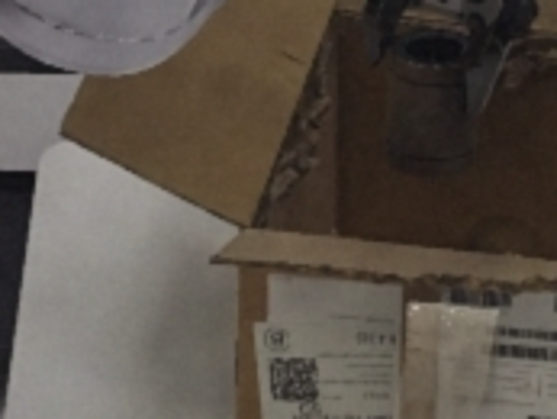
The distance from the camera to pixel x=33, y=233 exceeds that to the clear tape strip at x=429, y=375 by 0.3 metres.
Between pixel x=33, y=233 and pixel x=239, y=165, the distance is 0.3 metres.
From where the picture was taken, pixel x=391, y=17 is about 2.1 metres away.
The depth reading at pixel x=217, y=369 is 2.3 metres.
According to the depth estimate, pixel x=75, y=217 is 2.4 metres from the camera.
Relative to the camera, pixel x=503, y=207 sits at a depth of 2.4 metres.
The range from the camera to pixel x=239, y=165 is 2.1 metres.
